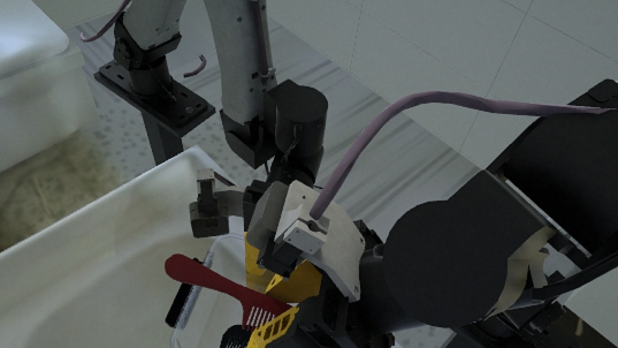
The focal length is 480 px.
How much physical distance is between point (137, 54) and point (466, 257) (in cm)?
60.3

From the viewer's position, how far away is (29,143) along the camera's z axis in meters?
1.67

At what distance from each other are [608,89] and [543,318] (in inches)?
10.93

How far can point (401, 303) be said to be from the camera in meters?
0.22

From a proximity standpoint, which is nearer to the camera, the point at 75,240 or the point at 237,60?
the point at 237,60

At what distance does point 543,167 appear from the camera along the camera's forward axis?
0.27 metres

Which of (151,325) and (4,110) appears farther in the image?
(4,110)

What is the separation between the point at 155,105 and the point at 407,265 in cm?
64.3

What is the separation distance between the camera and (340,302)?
0.30 meters

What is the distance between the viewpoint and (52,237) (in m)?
0.61

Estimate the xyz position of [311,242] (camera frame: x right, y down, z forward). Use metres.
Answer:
(0.001, 0.038, 0.266)

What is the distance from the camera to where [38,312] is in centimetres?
58.1

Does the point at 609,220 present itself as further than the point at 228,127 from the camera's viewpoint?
No

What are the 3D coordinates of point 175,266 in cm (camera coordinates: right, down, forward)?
(-10.1, 7.0, 36.4)

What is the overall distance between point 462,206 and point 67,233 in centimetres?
55.7

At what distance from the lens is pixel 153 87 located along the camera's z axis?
769 millimetres

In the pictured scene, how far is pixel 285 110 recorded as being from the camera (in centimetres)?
51.4

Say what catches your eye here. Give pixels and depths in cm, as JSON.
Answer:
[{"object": "black comb", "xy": [235, 335], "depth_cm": 48.9}, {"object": "dark red comb", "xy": [190, 274], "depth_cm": 36.6}]
